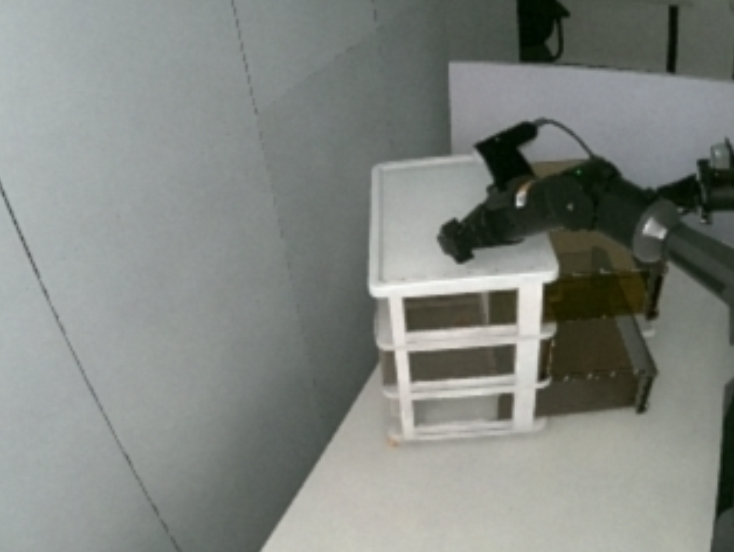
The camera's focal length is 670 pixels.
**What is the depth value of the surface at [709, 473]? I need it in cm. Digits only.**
85.0

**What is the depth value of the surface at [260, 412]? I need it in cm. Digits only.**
104.0

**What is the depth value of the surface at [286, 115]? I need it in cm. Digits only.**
96.1

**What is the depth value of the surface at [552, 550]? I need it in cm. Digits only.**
79.8

